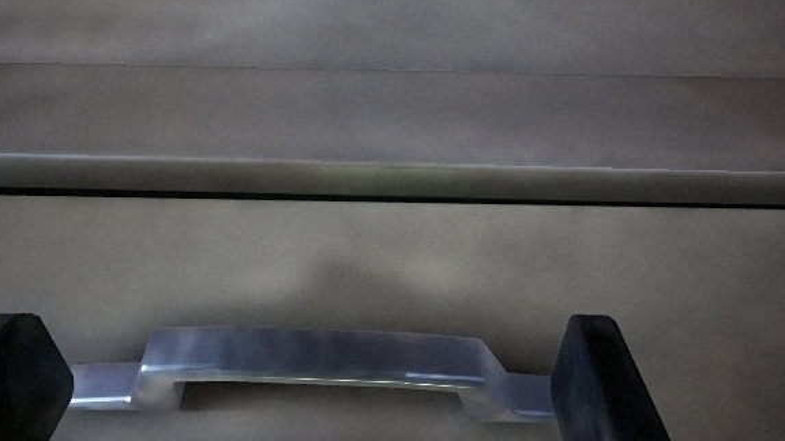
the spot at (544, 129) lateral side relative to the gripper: right
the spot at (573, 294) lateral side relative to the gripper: right
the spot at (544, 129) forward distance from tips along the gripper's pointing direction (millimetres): 101
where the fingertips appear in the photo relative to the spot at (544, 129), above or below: below
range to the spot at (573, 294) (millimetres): 147
